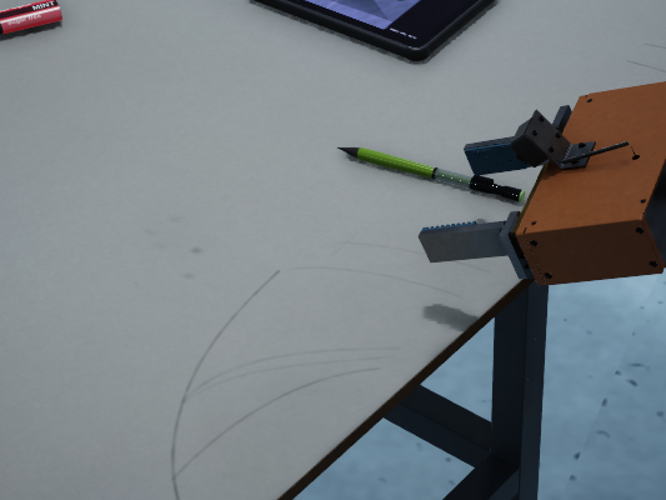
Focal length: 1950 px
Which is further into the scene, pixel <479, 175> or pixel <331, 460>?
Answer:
pixel <479, 175>
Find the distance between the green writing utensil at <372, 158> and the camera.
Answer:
1.46 metres
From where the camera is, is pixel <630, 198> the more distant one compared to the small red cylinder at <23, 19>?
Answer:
nope
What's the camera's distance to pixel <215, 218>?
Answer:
1.42 metres
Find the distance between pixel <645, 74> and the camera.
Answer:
1.54 metres
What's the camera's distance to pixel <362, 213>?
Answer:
1.42 metres
